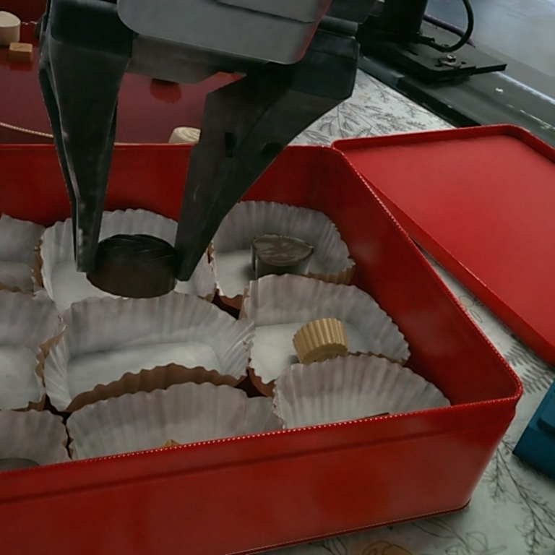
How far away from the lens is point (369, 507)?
0.270m

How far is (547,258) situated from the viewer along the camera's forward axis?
46.9cm

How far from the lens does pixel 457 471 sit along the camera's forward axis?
27.4 centimetres

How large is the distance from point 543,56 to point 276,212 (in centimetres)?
56.7

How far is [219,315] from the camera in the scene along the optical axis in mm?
350

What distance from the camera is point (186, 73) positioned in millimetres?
265

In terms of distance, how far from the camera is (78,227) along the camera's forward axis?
25.5 cm

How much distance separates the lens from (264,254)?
38.4cm

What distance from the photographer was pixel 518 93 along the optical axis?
0.714 metres

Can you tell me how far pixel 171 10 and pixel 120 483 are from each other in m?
0.139

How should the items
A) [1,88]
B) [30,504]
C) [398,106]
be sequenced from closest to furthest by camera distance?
[30,504] → [1,88] → [398,106]

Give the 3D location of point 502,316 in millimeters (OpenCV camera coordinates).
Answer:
(127, 22, 403)

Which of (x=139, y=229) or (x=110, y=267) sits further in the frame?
(x=139, y=229)

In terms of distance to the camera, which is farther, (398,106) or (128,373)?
(398,106)

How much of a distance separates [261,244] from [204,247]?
4.74 inches

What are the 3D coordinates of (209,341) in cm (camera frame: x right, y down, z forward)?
(-3.3, 3.1, 34.7)

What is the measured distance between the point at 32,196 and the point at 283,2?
0.846 feet

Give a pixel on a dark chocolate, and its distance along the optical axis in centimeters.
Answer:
(152, 269), 27.7 centimeters
